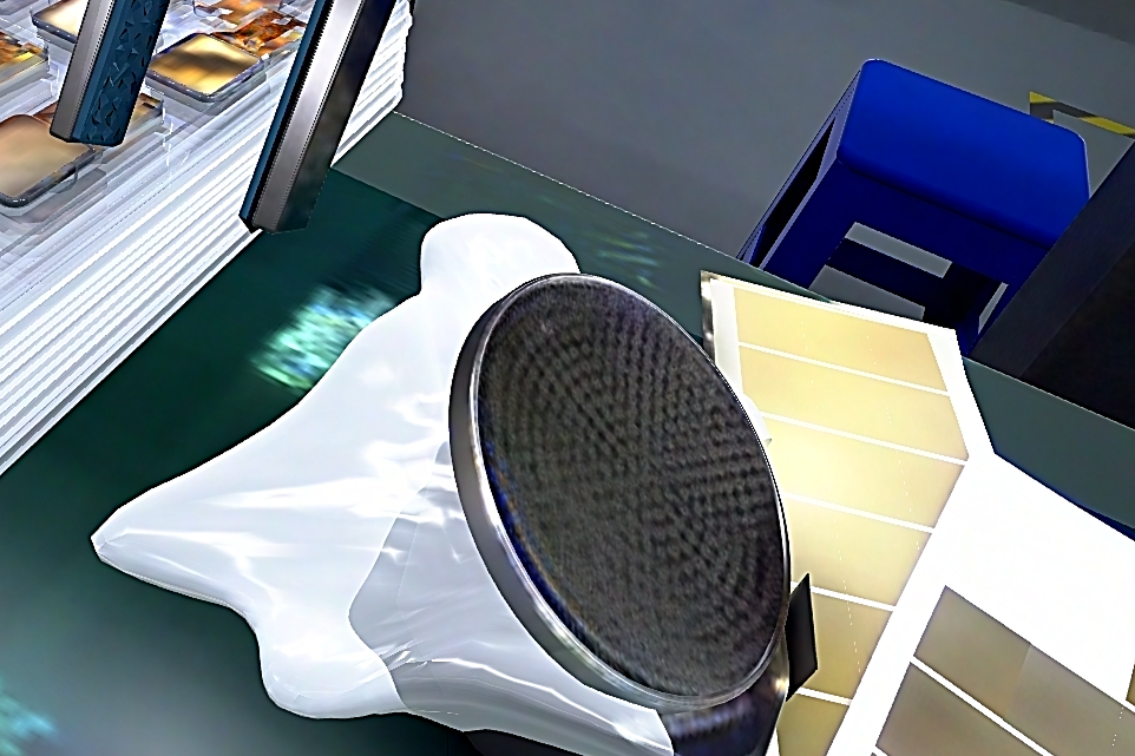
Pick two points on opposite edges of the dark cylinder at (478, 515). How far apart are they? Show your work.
Actual size ≈ 13.9 cm
Edges: (318, 383), (766, 753)
Size in pixels = √((766 − 318)² + (753 − 383)²) = 581 px
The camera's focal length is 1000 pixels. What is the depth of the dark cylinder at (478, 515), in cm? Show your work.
Distance = focal length × actual size ÷ size in pixels = 1000 × 13.9 ÷ 581 = 23.9 cm
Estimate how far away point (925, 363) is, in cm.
40.9
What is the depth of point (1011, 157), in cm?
116.2
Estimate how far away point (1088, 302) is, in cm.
66.9
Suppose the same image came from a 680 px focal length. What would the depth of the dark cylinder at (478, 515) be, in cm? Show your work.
Distance = focal length × actual size ÷ size in pixels = 680 × 13.9 ÷ 581 = 16.3 cm
